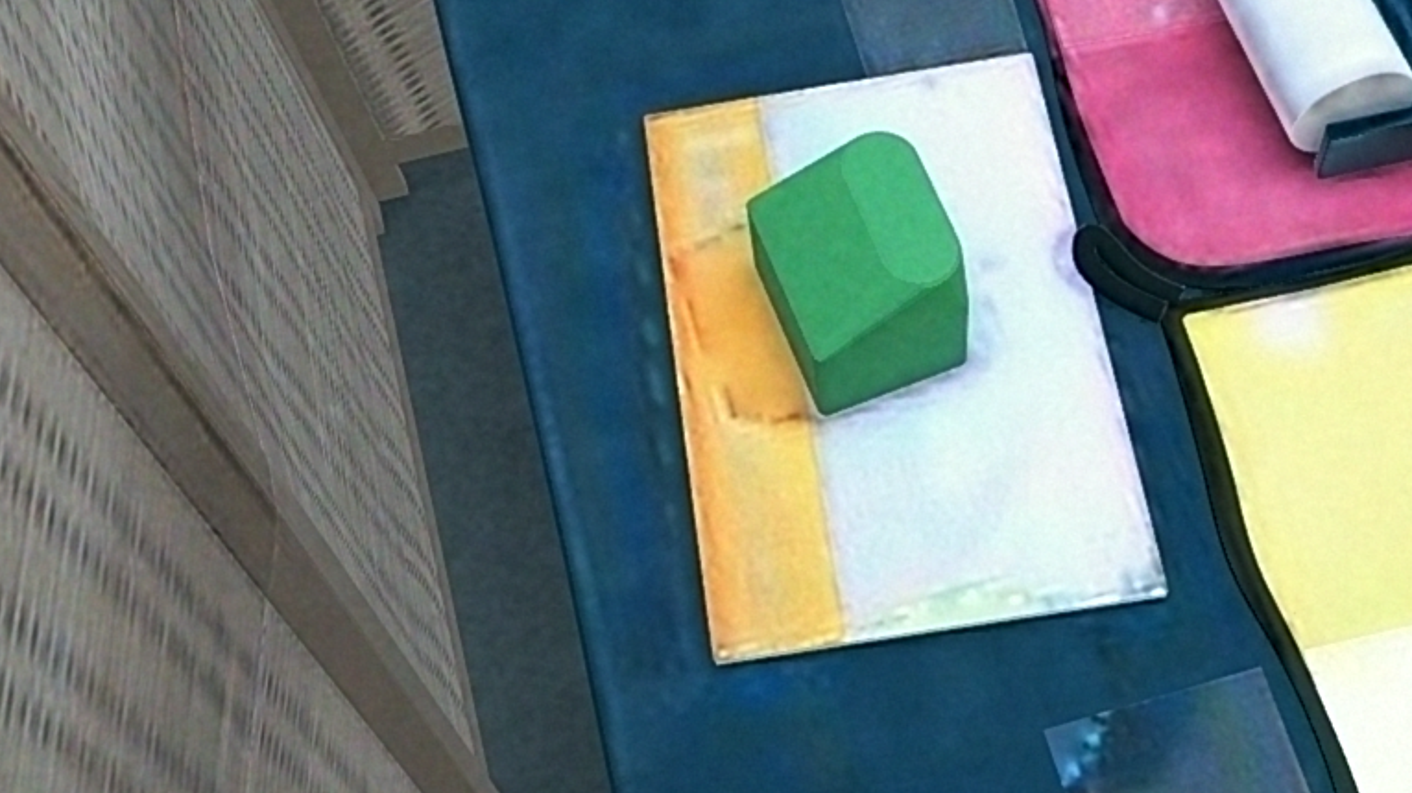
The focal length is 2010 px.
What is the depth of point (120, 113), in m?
0.84
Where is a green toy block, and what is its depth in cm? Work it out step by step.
Location: (842, 316)
Edge pixels: (817, 160), (913, 383)
Span in the image = sqrt((913 - 817)^2 + (383 - 160)^2) = 243 px
Physical span ≈ 8.1 cm
Depth = focal length * physical span / span in the image = 2010 * 8.1 / 243 = 67.0 cm
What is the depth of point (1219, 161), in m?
0.70
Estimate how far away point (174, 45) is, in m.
1.01
